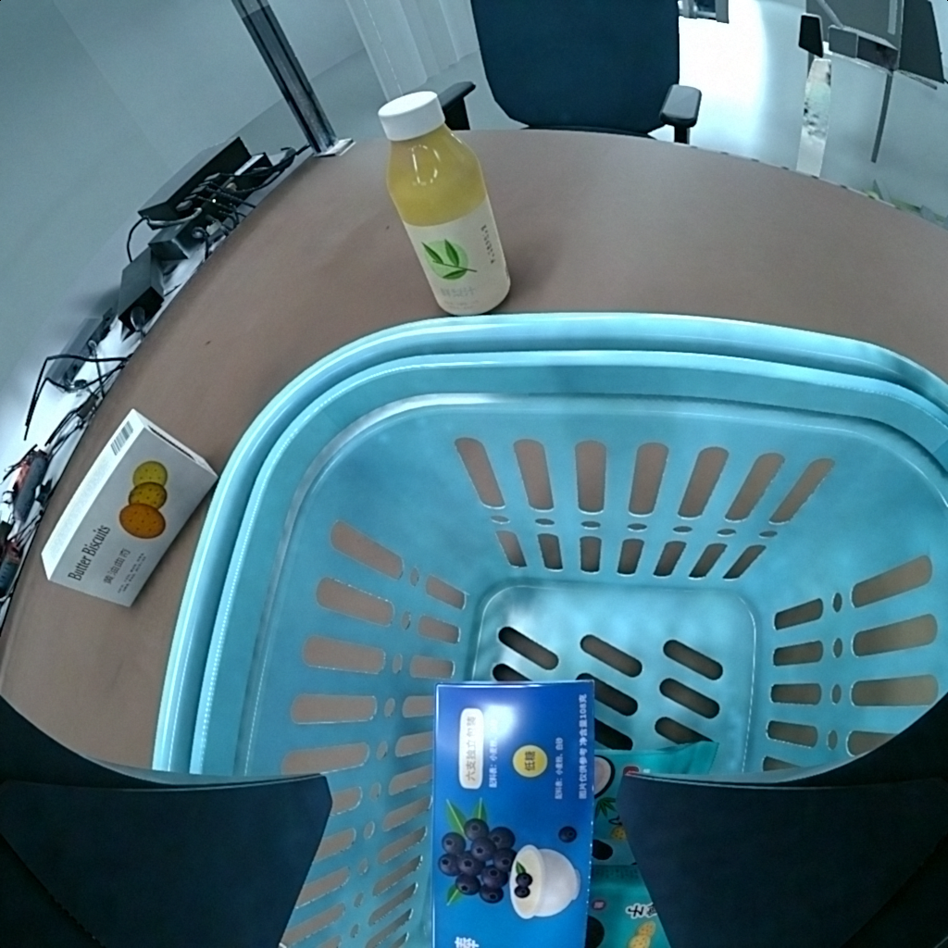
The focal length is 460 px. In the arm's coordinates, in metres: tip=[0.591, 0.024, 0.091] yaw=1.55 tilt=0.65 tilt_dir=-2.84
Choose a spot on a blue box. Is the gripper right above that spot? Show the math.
Blue box: at (503, 798)
Where the gripper would land: (512, 758)
Gap right in the image: about -0.004 m
Gap up in the image: about -0.016 m
Image right, in the arm's axes = (cos(yaw), sin(yaw)) = (cos(1.55), sin(1.55)) = (0.021, 1.000)
Image up, in the arm's axes = (-sin(yaw), cos(yaw)) = (-1.000, 0.021)
Move = gap right * image right + gap up * image up = -0.004 * (0.021, 1.000) + (-0.016) * (-1.000, 0.021) = (0.016, -0.004) m
Goal = tip + move = (0.591, 0.024) + (0.016, -0.004) = (0.607, 0.020) m
Distance to move = sqrt(0.016^2 + (-0.004)^2) = 0.016 m
Lined up (within 0.02 m)? 0.016 < 0.02, so yes
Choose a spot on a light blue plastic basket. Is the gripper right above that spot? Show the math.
Light blue plastic basket: at (555, 391)
Where the gripper would land: (512, 758)
Gap right in the image: about 0.026 m
Gap up in the image: about 0.104 m
Image right, in the arm's axes = (cos(yaw), sin(yaw)) = (cos(1.55), sin(1.55)) = (0.021, 1.000)
Image up, in the arm's axes = (-sin(yaw), cos(yaw)) = (-1.000, 0.021)
Move = gap right * image right + gap up * image up = 0.026 * (0.021, 1.000) + 0.104 * (-1.000, 0.021) = (-0.103, 0.028) m
Goal = tip + move = (0.591, 0.024) + (-0.103, 0.028) = (0.488, 0.052) m
Distance to move = sqrt((-0.103)^2 + 0.028^2) = 0.107 m
Lined up (within 0.02 m)? 0.107 >= 0.02, so no
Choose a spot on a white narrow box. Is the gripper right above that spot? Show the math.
White narrow box: at (142, 524)
Where the gripper would land: (512, 758)
Gap right in the image: about -0.313 m
Gap up in the image: about 0.129 m
Image right, in the arm's axes = (cos(yaw), sin(yaw)) = (cos(1.55), sin(1.55)) = (0.021, 1.000)
Image up, in the arm's axes = (-sin(yaw), cos(yaw)) = (-1.000, 0.021)
Move = gap right * image right + gap up * image up = -0.313 * (0.021, 1.000) + 0.129 * (-1.000, 0.021) = (-0.136, -0.310) m
Goal = tip + move = (0.591, 0.024) + (-0.136, -0.310) = (0.455, -0.286) m
Distance to move = sqrt((-0.136)^2 + (-0.310)^2) = 0.339 m
Lined up (within 0.02 m)? 0.339 >= 0.02, so no
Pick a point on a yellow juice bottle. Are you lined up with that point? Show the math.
Yellow juice bottle: at (464, 273)
Where the gripper would land: (512, 758)
Gap right in the image: about -0.032 m
Gap up in the image: about 0.303 m
Image right, in the arm's axes = (cos(yaw), sin(yaw)) = (cos(1.55), sin(1.55)) = (0.021, 1.000)
Image up, in the arm's axes = (-sin(yaw), cos(yaw)) = (-1.000, 0.021)
Move = gap right * image right + gap up * image up = -0.032 * (0.021, 1.000) + 0.303 * (-1.000, 0.021) = (-0.304, -0.026) m
Goal = tip + move = (0.591, 0.024) + (-0.304, -0.026) = (0.287, -0.002) m
Distance to move = sqrt((-0.304)^2 + (-0.026)^2) = 0.305 m
Lined up (within 0.02 m)? 0.305 >= 0.02, so no
